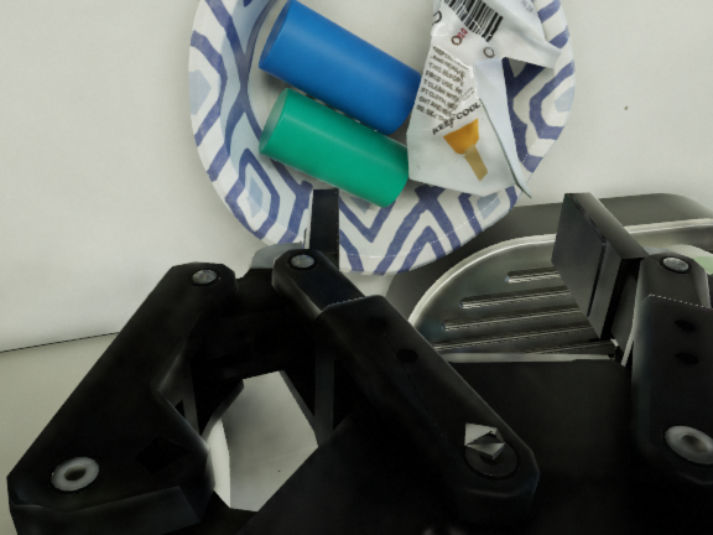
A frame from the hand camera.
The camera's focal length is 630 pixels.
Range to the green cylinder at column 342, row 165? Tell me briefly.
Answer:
From the lens, the green cylinder at column 342, row 165 is about 25.7 cm away.
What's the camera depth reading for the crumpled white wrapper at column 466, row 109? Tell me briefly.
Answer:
The depth of the crumpled white wrapper at column 466, row 109 is 23.3 cm.
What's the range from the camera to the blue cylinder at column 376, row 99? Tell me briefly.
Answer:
The distance from the camera to the blue cylinder at column 376, row 99 is 24.8 cm.
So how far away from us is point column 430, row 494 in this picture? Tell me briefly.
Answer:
The depth of point column 430, row 494 is 7.7 cm.
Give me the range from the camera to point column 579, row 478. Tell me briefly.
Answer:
In this image, the depth of point column 579, row 478 is roughly 7.9 cm.
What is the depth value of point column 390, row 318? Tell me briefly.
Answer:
Point column 390, row 318 sits 9.8 cm from the camera.
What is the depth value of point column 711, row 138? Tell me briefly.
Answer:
Point column 711, row 138 has a depth from the camera of 32.2 cm.
